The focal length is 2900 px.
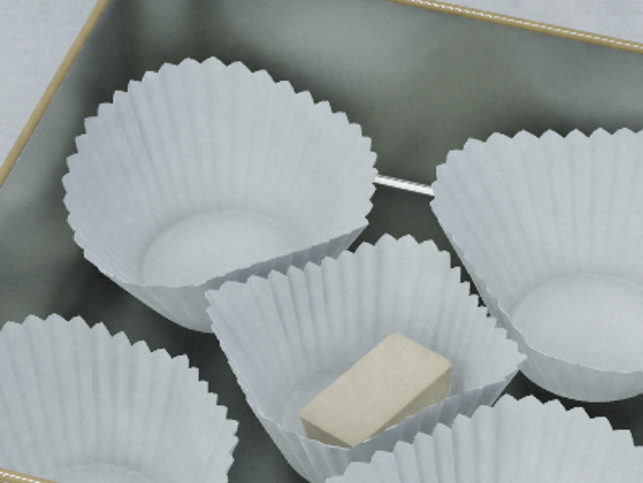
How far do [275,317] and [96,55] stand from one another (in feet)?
0.27

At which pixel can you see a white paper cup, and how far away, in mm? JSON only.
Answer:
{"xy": [196, 223], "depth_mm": 741}

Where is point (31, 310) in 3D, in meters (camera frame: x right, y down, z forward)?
(-0.071, 0.017, 0.709)

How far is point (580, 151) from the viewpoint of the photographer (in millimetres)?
717

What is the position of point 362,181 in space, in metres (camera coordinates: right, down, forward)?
(0.010, -0.015, 0.714)

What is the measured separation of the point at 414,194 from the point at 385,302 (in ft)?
0.19

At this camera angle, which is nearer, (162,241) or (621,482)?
(621,482)

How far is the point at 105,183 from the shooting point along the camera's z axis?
28.30 inches

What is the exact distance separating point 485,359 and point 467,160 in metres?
0.06

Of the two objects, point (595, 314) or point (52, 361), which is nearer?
point (52, 361)

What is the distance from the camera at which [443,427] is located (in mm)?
646

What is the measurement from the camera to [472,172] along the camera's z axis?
2.337 feet

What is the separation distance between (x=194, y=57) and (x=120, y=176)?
0.144 ft

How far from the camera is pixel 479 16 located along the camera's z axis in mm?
708

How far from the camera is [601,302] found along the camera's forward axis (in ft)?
2.37

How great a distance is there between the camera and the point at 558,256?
28.56 inches

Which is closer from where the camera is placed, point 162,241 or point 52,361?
point 52,361

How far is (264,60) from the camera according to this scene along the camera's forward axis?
74.1 centimetres
